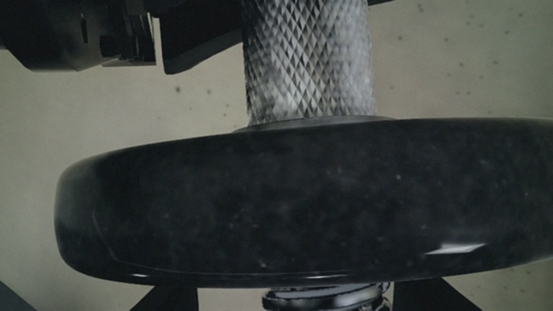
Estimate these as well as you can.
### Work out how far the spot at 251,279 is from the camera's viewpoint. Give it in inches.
~1.7 inches

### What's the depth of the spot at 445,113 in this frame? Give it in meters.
~0.197 meters

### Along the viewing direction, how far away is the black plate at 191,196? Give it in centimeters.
~4.5 centimeters

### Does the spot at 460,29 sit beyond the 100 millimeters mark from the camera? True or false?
true

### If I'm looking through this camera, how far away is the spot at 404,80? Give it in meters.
~0.203 meters

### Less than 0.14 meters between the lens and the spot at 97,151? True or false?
false

